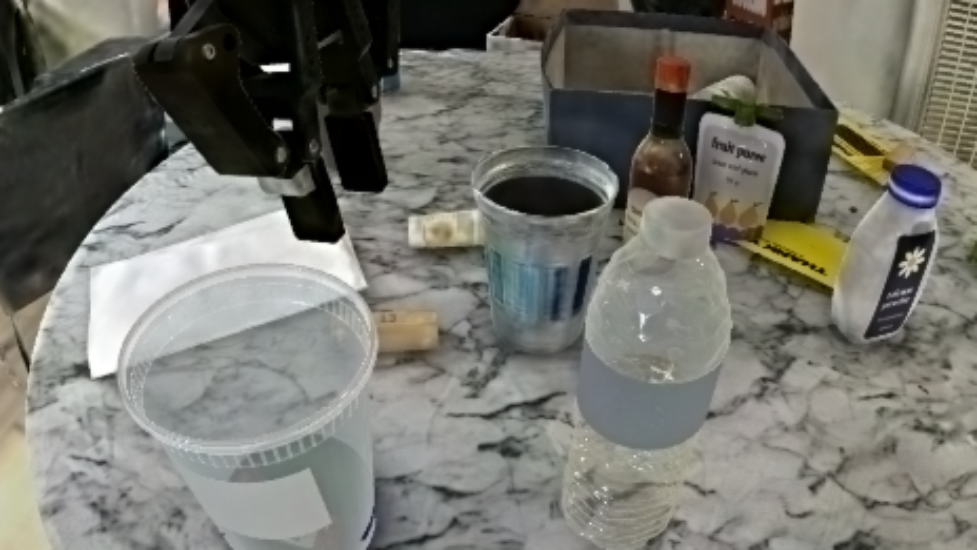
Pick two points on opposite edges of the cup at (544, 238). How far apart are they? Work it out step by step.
Actual span ~ 14.5 cm
Opposite edges: (544, 145), (544, 353)
Span in the image = 353 - 145 = 208 px
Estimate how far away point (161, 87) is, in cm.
18.8
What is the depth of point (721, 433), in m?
0.387
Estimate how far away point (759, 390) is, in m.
0.416
